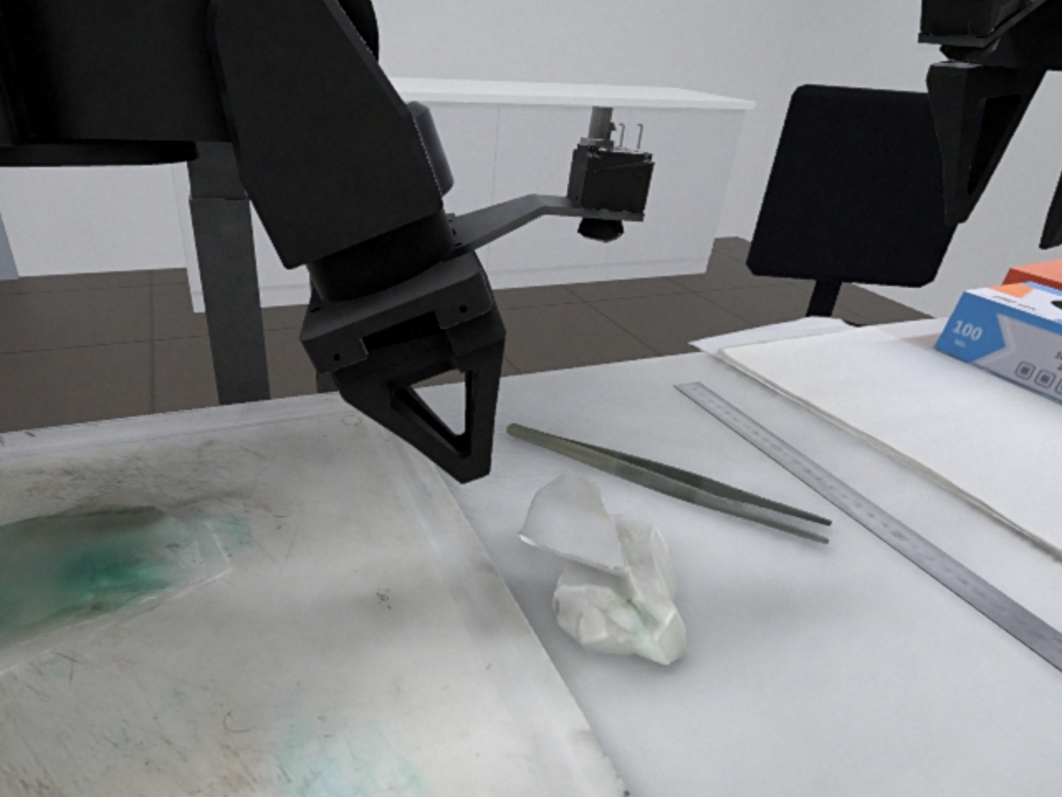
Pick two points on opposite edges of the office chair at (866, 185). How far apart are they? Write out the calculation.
Real size ≈ 46.9 cm
Edge pixels: (833, 310), (893, 89)
Size in the image = √((893 - 833)² + (310 - 89)²) = 229 px
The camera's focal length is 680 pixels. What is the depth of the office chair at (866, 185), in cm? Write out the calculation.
Depth = focal length × real size / size in the image = 680 × 46.9 / 229 = 139.3 cm
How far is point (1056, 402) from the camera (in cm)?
55.6
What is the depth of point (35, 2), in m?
0.192
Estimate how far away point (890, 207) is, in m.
1.446
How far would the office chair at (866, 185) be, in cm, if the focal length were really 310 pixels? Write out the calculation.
Depth = focal length × real size / size in the image = 310 × 46.9 / 229 = 63.5 cm
